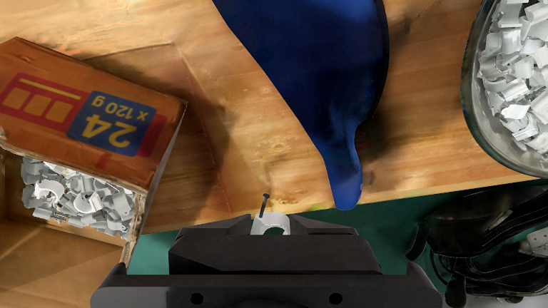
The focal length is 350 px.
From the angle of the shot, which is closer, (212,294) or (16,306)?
(212,294)

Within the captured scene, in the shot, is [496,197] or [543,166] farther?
[496,197]

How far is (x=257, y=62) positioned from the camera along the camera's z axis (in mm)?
288

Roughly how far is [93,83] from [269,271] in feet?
0.772

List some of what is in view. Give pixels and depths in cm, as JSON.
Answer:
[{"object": "blue cloth", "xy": [347, 59], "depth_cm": 28.1}, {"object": "white plastic clip", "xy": [278, 221], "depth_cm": 19.4}]

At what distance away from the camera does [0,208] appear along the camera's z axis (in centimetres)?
37.3

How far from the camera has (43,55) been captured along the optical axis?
274 millimetres

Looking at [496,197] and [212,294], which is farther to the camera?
[496,197]

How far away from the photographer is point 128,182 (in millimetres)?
214

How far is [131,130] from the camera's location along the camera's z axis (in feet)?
0.823

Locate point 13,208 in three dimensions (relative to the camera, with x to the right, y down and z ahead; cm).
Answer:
(-28.6, 6.0, 38.4)

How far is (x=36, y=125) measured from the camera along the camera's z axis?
0.703ft

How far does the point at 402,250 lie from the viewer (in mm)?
611

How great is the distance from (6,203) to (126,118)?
0.235m

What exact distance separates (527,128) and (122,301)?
1.026 feet

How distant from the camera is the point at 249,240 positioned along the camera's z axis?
12.3 cm

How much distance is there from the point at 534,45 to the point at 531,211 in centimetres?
37.9

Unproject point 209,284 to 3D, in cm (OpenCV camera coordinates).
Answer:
(-1.9, 3.8, 10.0)
